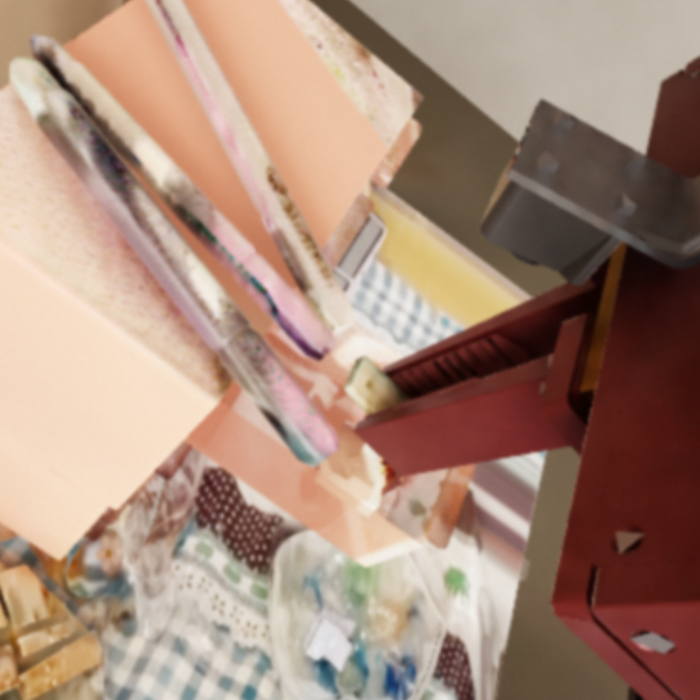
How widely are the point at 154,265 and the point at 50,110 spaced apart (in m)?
0.051

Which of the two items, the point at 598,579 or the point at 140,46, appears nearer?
the point at 598,579

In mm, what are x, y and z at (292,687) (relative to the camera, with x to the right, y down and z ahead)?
(-33, 191, 395)

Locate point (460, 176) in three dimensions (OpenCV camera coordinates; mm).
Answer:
(297, -468, 1942)

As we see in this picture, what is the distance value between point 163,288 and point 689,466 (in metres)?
0.143

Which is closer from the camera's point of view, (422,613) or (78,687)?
(78,687)

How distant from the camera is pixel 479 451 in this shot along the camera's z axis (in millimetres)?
186

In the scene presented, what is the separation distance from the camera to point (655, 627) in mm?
90

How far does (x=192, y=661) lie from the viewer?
380 millimetres

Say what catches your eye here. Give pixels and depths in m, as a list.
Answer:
- clear shallow container (392,593): 0.455 m
- mottled pen (286,407): 0.186 m

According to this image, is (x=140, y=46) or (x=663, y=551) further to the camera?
(x=140, y=46)

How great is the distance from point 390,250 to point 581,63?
1616 mm

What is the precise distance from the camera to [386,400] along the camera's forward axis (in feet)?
0.692

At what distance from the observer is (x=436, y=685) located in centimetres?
44.8

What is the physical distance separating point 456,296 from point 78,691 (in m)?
0.418

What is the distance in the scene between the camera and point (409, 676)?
43.2 cm

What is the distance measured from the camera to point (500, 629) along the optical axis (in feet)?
1.615

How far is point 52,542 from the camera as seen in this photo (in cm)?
34.6
